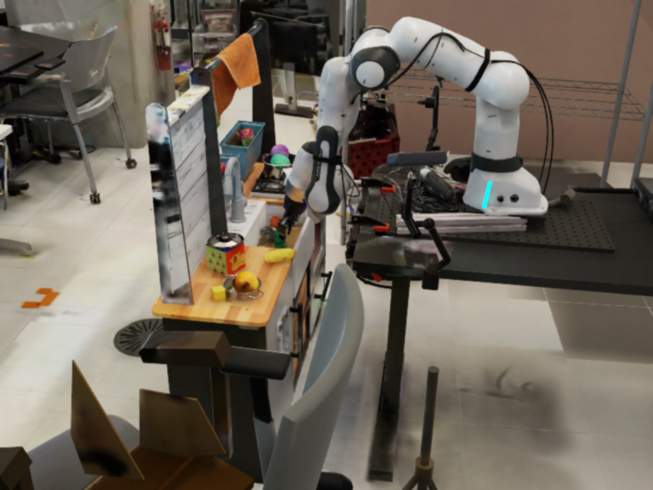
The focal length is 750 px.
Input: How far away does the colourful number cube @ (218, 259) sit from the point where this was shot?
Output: 2.01 m
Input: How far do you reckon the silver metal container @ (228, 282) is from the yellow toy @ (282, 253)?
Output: 0.20 m
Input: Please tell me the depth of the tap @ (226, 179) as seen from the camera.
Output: 2.18 m
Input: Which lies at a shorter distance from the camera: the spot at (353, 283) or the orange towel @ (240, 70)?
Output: The spot at (353, 283)
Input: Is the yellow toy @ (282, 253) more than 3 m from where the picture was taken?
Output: No
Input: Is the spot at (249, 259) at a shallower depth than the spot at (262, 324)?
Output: No
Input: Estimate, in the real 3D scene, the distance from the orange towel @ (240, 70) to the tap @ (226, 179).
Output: 0.34 m
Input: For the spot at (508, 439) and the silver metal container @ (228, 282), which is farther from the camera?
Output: The spot at (508, 439)
